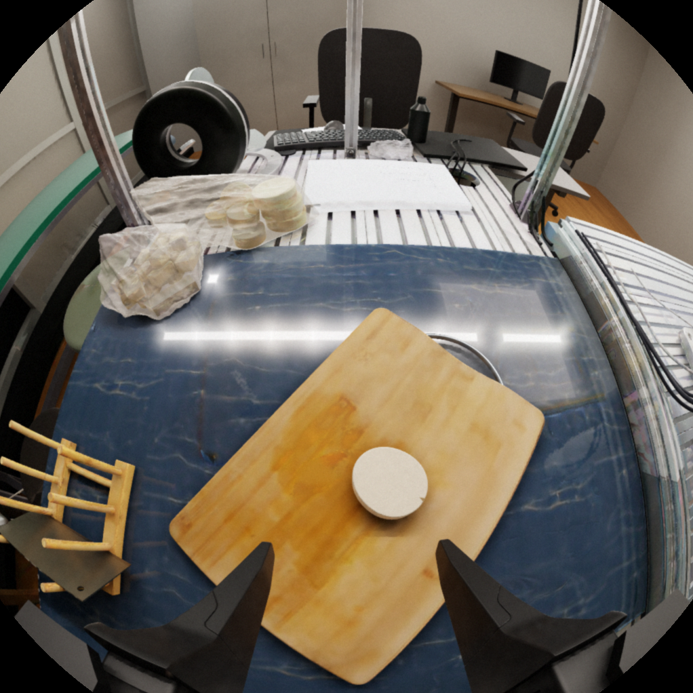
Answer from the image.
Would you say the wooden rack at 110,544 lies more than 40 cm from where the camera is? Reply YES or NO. NO.
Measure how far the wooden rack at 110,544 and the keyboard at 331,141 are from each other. About 89.6 cm.
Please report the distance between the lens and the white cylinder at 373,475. About 22.4 cm.
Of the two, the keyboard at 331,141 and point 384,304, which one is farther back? The keyboard at 331,141.
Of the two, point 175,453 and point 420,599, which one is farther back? Point 175,453.
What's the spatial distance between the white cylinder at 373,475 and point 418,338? About 15.8 cm.
